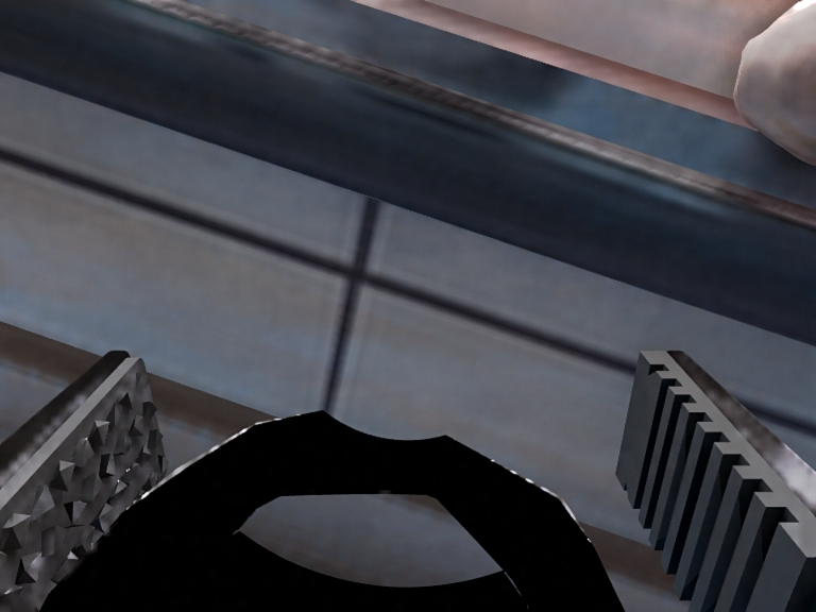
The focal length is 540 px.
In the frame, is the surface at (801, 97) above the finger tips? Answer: Yes
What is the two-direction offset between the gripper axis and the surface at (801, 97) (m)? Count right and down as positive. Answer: (+0.065, -0.047)
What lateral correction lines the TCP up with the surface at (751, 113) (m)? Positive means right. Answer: +0.064
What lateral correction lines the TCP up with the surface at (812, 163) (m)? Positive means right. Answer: +0.074
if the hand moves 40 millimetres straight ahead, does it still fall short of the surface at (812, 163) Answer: No
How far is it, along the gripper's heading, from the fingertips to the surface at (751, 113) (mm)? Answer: 30
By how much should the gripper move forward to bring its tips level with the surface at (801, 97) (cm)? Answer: 2.0
